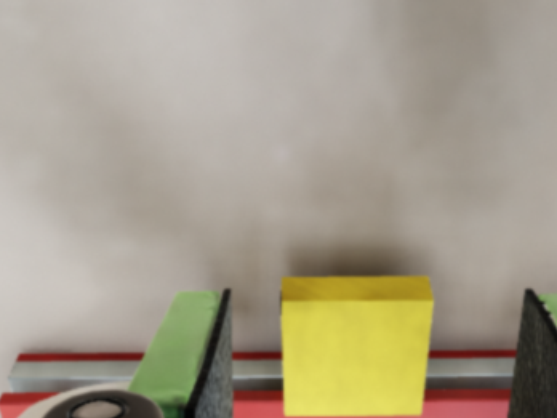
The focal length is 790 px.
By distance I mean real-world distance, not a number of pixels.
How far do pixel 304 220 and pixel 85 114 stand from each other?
1.54 inches

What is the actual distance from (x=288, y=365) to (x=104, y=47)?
58 millimetres

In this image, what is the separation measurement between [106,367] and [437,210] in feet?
0.219

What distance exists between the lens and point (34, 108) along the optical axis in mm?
124

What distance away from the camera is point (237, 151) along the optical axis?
0.126m

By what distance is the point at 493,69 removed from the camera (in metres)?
0.118

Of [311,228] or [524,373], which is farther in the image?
[311,228]

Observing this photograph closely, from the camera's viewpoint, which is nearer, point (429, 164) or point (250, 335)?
point (429, 164)

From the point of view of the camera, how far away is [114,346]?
149 mm

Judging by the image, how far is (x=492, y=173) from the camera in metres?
0.127

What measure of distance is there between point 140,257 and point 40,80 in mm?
34

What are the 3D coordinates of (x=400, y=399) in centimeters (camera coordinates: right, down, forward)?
(2.1, 3.3, 13.4)

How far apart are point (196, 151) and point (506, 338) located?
68mm

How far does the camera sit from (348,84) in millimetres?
120

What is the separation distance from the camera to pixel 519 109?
12.1 cm

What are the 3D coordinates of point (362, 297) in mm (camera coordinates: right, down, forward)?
(13, 14, 123)

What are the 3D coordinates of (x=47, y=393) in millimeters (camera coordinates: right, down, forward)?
(-41, 33, 141)

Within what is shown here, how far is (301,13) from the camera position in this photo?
11.4 centimetres

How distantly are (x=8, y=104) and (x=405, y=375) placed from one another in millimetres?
77

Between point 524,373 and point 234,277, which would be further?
point 234,277

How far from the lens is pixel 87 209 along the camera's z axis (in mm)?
133
